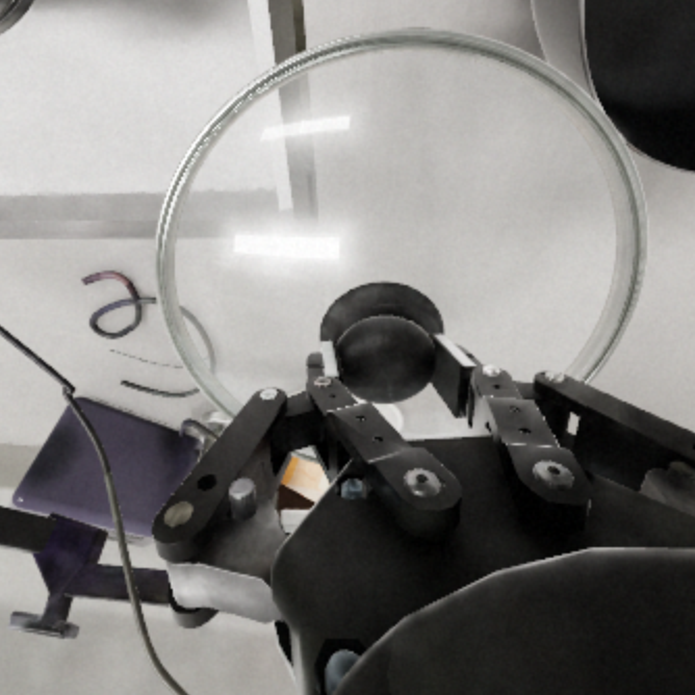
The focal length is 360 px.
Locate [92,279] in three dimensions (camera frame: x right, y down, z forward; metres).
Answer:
(-0.314, -0.085, 0.397)

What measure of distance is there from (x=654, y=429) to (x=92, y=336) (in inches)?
24.10

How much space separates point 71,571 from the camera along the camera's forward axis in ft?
0.911

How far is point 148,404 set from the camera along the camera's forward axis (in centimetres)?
66.3

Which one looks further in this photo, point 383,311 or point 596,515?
point 383,311

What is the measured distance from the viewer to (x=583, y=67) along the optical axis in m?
0.165

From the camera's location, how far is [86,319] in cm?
46.9

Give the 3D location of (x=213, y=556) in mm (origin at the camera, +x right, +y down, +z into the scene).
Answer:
(-28, 41, 73)

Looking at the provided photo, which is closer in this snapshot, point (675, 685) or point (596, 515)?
point (675, 685)

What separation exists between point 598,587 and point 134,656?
0.919 metres

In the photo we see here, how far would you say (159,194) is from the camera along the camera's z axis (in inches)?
20.40

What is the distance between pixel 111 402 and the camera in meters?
0.663

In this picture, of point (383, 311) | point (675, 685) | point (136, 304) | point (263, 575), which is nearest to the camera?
point (675, 685)

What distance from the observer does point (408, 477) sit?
0.073 metres

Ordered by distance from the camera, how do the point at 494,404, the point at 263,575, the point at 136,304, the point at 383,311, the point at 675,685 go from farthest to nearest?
the point at 136,304 → the point at 383,311 → the point at 494,404 → the point at 263,575 → the point at 675,685

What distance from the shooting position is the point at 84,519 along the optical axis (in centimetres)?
57.6

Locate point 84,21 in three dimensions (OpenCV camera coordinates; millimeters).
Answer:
(-305, -374, 348)

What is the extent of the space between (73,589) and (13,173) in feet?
1.955

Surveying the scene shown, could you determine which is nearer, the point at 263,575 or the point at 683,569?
the point at 683,569

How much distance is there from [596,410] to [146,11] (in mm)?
543

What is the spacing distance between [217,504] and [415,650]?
0.051 metres

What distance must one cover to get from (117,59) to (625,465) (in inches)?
23.10

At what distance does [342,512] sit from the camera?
7.8 cm
